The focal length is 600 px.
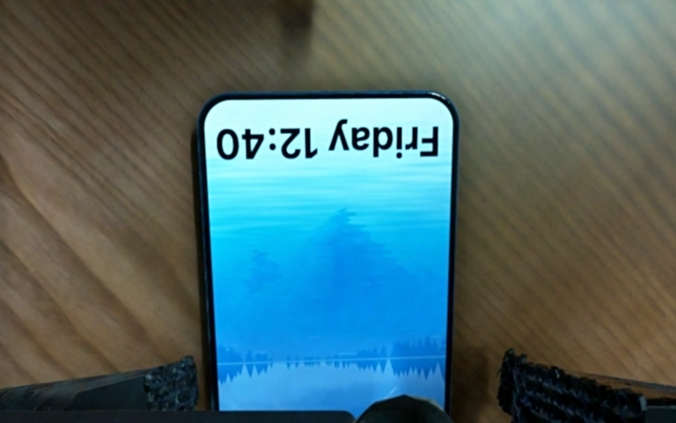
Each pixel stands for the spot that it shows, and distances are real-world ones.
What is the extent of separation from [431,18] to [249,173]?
0.227 ft

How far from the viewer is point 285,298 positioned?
0.595 feet

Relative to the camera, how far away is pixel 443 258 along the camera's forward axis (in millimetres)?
182

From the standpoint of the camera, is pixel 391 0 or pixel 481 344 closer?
pixel 391 0

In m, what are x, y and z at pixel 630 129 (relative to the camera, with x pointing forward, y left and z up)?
(0.183, -0.089, 0.025)

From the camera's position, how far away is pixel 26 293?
7.45 inches

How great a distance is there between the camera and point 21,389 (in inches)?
4.53

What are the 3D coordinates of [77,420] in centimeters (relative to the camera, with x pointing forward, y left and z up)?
(10.2, 4.4, -3.5)

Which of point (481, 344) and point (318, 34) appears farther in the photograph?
point (481, 344)

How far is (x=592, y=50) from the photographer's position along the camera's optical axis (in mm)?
178

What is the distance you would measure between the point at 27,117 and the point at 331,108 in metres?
0.090

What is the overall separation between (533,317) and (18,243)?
0.537 feet

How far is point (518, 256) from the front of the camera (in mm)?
191

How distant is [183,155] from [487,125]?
0.301 feet

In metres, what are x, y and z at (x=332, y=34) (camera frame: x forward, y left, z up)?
(0.176, 0.002, 0.051)

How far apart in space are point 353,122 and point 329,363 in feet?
0.243

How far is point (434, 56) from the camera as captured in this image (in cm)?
17.8

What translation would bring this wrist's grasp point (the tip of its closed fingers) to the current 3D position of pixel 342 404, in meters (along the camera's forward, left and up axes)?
(0.004, 0.002, -0.009)

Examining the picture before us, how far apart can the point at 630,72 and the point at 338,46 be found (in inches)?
3.44

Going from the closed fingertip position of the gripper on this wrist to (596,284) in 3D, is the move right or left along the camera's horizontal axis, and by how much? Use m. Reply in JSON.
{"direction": "right", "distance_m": 0.079}

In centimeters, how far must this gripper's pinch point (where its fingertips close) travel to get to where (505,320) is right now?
5.4

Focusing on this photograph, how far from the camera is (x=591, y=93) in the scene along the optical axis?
18.1 centimetres

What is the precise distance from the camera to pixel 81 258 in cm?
18.7
